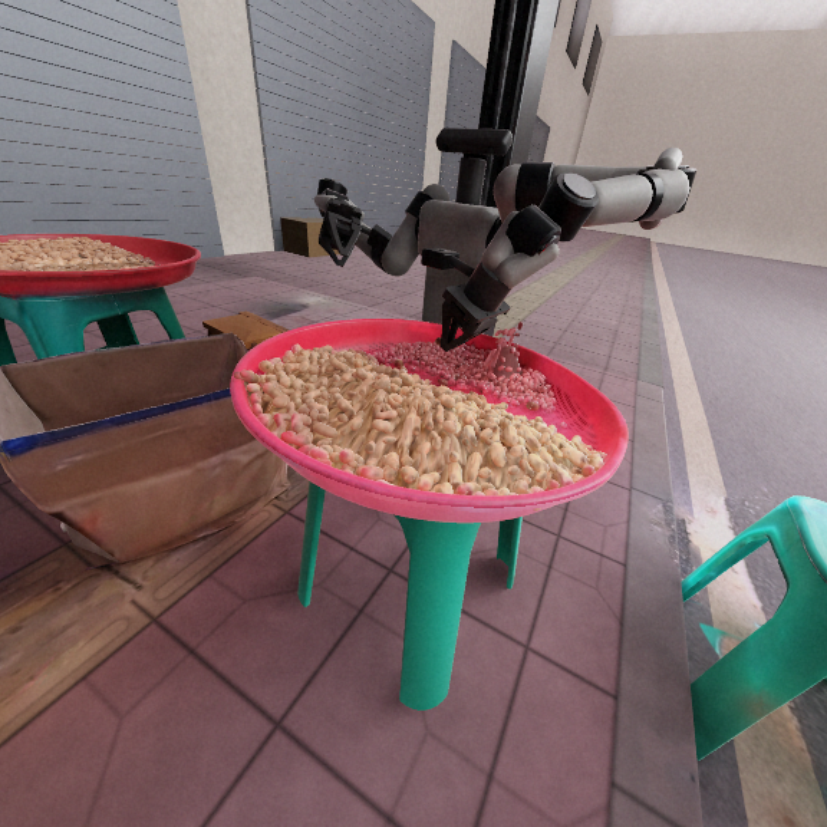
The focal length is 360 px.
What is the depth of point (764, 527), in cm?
67.6
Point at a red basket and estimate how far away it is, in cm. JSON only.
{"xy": [580, 405], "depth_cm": 57.5}
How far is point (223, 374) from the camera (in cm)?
99.2
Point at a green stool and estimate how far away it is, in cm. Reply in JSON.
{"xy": [430, 623], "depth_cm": 49.9}
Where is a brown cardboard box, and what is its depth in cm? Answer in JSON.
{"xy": [164, 455], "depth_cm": 69.5}
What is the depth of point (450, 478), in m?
0.343
